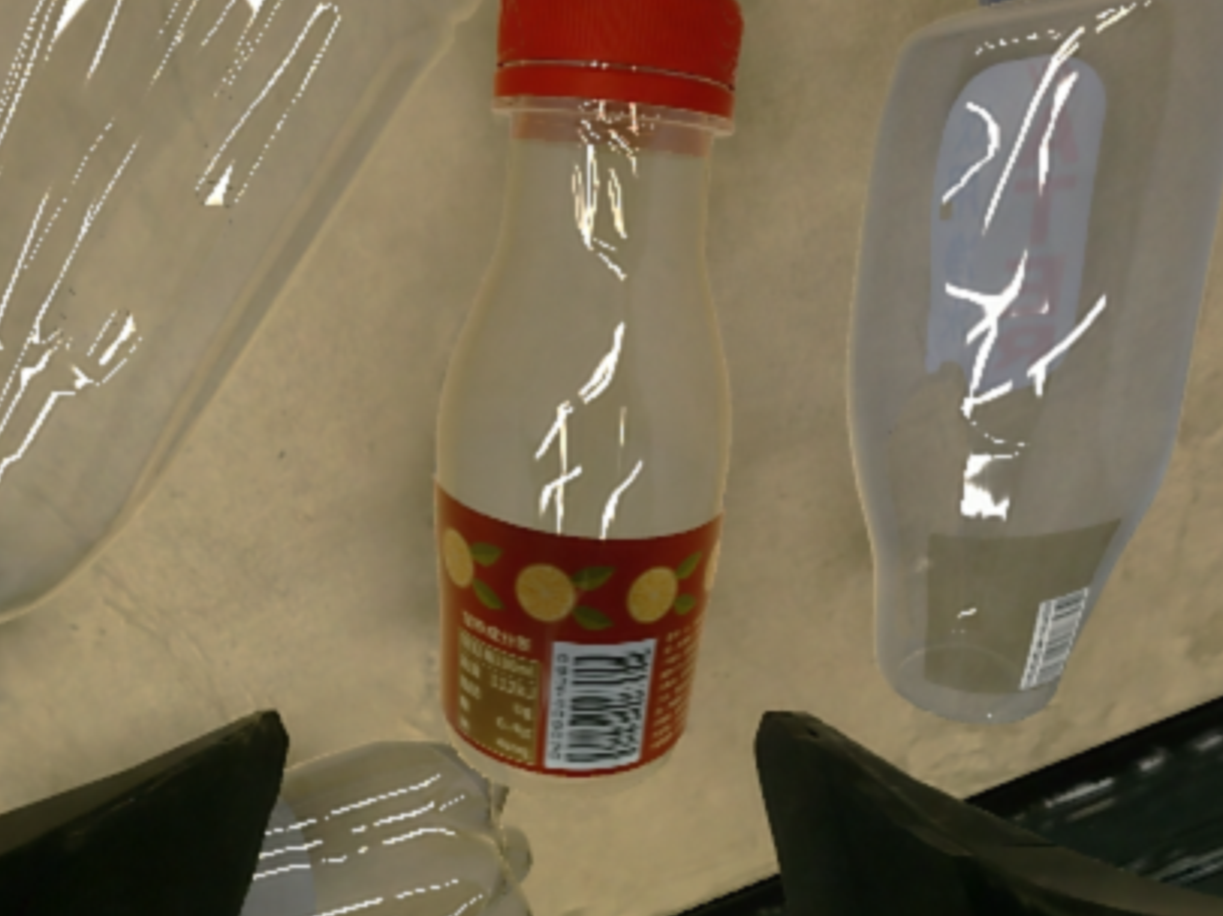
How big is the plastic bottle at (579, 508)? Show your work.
Actual size: about 12.9 cm
Edge pixels: (561, 798), (607, 63)
Size in pixels = sqrt((607 - 561)^2 + (798 - 63)^2) = 736 px
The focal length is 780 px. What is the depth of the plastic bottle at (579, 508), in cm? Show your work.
Distance from the camera = focal length * actual size / size in pixels = 780 * 12.9 / 736 = 13.7 cm
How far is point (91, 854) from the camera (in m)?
0.088
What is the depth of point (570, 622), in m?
0.142
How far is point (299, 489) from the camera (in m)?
0.185
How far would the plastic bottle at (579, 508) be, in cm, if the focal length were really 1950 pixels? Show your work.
Distance from the camera = focal length * actual size / size in pixels = 1950 * 12.9 / 736 = 34.2 cm
